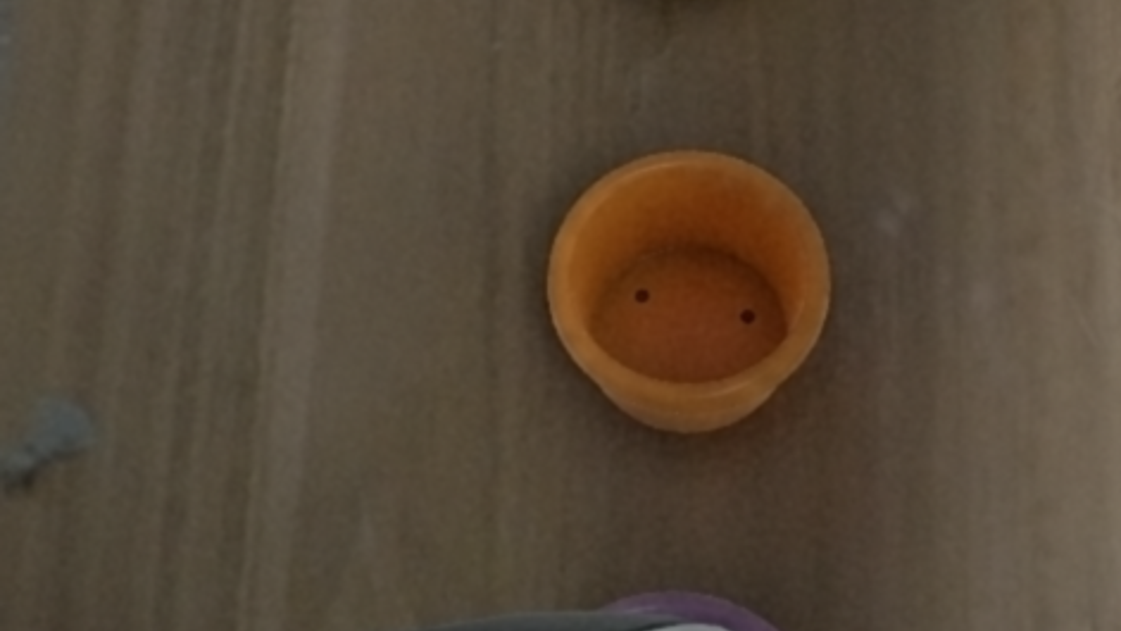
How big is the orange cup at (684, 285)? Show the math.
Physical size: about 5.6 cm
Endpoints: (592, 378), (785, 185)
Size in pixels = sqrt((785 - 592)^2 + (378 - 185)^2) = 273 px
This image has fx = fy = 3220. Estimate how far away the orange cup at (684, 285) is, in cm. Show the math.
Distance from the camera = focal length * physical size / size in pixels = 3220 * 5.6 / 273 = 66.1 cm
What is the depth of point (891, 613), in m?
0.642
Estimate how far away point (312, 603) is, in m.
0.640
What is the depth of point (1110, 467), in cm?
65.8
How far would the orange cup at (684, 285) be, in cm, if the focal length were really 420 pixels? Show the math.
Distance from the camera = focal length * physical size / size in pixels = 420 * 5.6 / 273 = 8.6 cm
